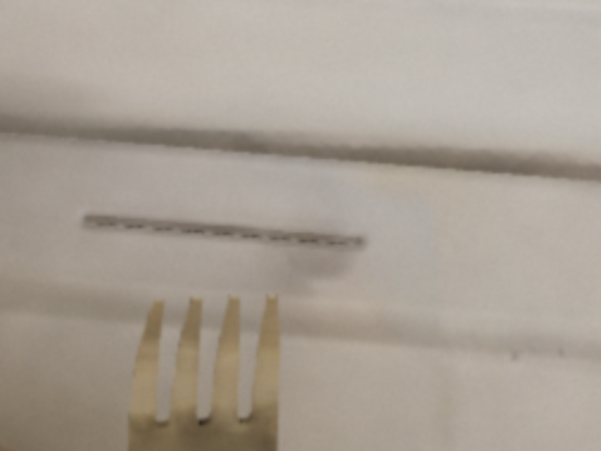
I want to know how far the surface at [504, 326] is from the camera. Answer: 0.353 m
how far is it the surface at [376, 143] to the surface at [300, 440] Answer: 0.095 m
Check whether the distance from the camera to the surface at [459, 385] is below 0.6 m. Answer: Yes
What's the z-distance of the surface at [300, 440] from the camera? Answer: 0.339 m
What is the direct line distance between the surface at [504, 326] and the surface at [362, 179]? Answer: 0.061 m
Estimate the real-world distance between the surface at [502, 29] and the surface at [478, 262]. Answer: 0.075 m
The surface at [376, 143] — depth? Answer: 0.367 m
